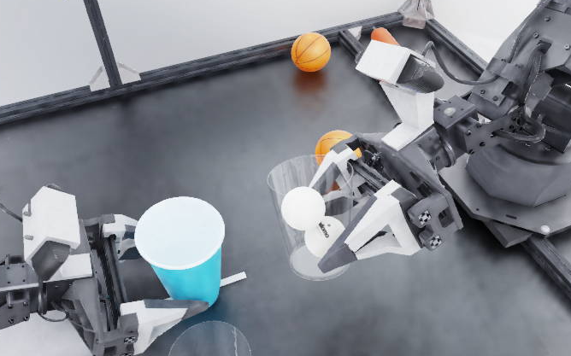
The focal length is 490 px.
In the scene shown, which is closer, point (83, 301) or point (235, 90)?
point (83, 301)

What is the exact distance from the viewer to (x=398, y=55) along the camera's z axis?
388 millimetres

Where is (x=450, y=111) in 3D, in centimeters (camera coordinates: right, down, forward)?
(14.7, -5.9, 44.2)

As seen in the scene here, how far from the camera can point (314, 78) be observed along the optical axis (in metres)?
0.861

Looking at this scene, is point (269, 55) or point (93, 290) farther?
point (269, 55)

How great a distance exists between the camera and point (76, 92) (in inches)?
31.84

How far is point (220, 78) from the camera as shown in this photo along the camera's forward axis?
860 mm

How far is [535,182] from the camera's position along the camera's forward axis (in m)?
0.598

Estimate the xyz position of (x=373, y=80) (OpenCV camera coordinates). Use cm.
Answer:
(15.2, -16.9, 85.6)

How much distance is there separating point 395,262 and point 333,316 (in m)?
0.108

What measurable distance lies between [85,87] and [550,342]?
0.752 m

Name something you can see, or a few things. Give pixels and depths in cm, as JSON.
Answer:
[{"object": "blue cup", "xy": [167, 236], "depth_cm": 54.7}, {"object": "basketball", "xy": [318, 51], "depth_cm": 82.5}]

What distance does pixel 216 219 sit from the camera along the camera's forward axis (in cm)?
51.4

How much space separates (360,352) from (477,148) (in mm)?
247

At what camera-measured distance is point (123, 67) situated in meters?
0.816

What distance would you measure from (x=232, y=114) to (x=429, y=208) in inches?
18.50

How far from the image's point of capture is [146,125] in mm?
777

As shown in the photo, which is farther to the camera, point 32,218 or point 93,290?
point 93,290
